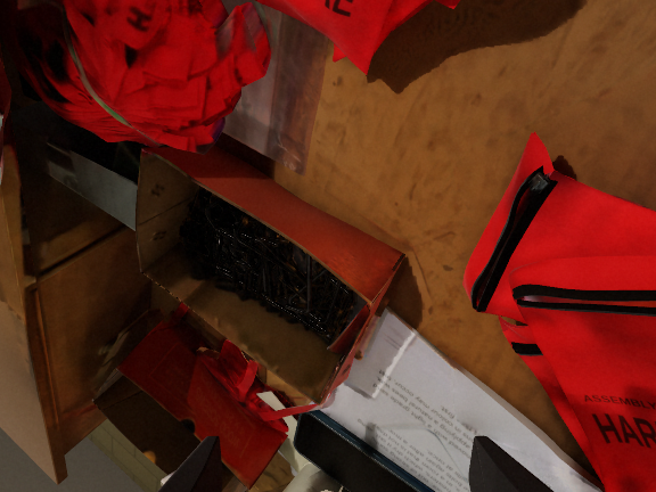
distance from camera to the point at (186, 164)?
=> roughly 0.414 metres
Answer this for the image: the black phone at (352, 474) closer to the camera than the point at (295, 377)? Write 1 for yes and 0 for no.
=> 0
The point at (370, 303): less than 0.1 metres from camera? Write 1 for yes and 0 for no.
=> 0
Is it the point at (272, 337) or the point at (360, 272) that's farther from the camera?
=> the point at (272, 337)
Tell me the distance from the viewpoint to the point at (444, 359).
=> roughly 0.443 metres
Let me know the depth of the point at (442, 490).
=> roughly 0.523 metres
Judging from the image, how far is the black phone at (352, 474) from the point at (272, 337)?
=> roughly 0.184 metres
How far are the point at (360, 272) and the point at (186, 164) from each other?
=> roughly 0.146 metres
